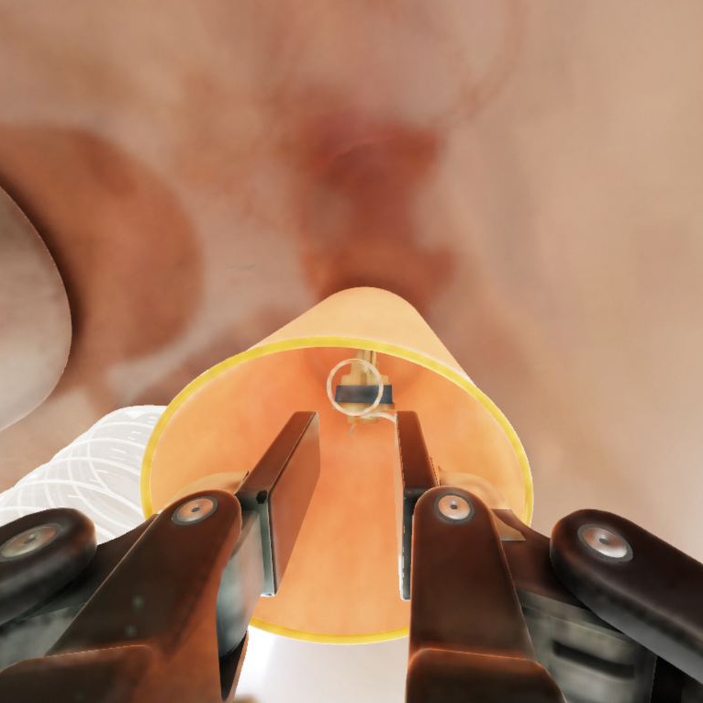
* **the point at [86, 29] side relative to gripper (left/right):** left
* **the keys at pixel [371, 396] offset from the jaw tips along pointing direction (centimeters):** 3.5
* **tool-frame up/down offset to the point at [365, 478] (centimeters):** down 2.3
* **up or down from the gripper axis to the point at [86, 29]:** up
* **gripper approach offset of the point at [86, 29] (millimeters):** 28
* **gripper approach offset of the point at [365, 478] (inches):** 0.7
